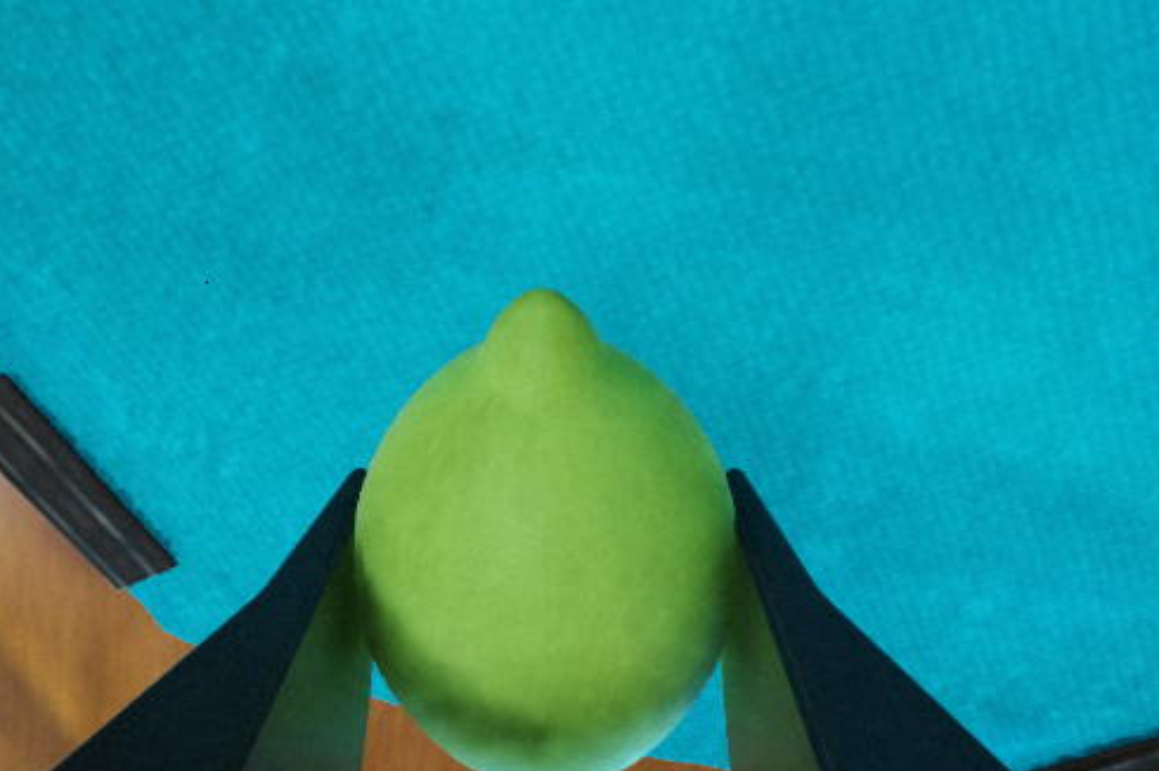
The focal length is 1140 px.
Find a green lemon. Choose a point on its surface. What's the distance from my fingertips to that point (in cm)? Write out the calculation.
Where the fingertips would meet: at (554, 509), depth ≈ 14.7 cm
Green lemon: at (519, 488), depth ≈ 11.5 cm
Forward = object depth − fingertip depth = 11.5 − 14.7 = -3.2 cm
Right of the fingertips ≈ -0.3 cm
Down from the fingertips ≈ -0.5 cm
Straight-line distance = √(forward² + right² + down²) = √((-3.2)² + (-0.3)² + (-0.5)²) = 3.3 cm
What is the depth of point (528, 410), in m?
0.117
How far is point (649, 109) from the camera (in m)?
0.174
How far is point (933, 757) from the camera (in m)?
0.096
